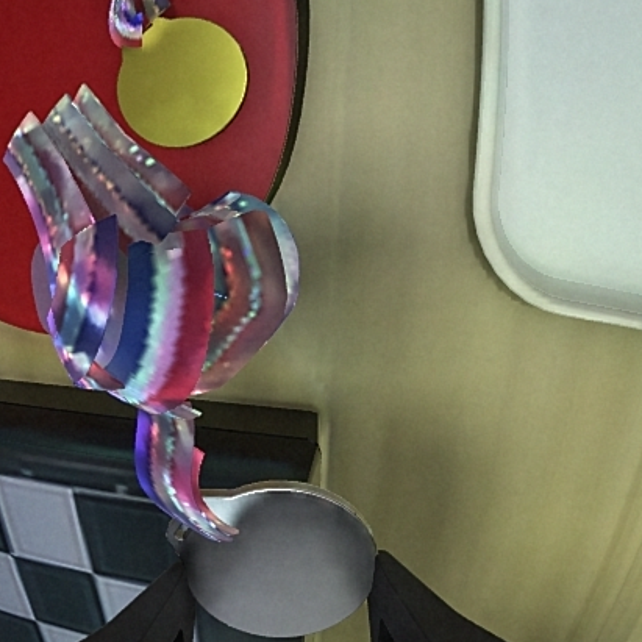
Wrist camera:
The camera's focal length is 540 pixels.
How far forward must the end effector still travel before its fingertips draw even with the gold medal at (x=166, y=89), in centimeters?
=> About 7.1 centimeters
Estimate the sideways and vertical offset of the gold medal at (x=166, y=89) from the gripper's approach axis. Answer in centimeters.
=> Left 3.2 centimeters, up 10.6 centimeters
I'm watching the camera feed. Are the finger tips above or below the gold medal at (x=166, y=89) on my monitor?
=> Below
